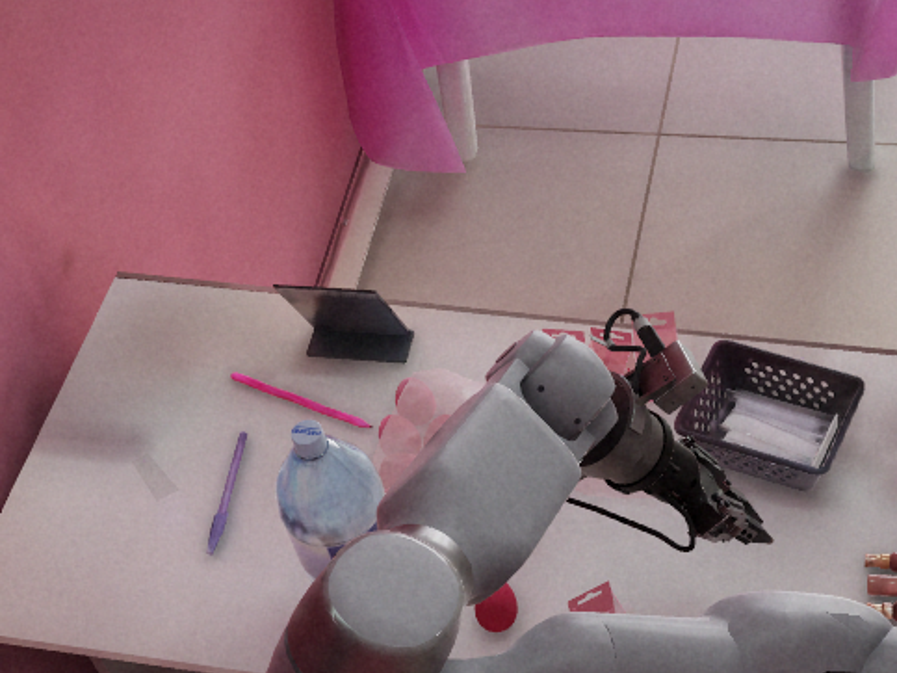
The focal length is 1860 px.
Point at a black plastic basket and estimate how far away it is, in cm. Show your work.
Position in the image: (721, 354)
Edge pixels: (749, 475), (785, 355)
Apparent span = sqrt((785 - 749)^2 + (475 - 355)^2) = 125 px
True span: about 12.3 cm
Depth = focal length * true span / apparent span = 1860 * 12.3 / 125 = 183.0 cm
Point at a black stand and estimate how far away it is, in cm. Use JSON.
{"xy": [350, 328], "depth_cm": 196.5}
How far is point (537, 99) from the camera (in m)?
3.291
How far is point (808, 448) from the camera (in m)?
1.791
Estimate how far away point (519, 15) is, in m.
2.827
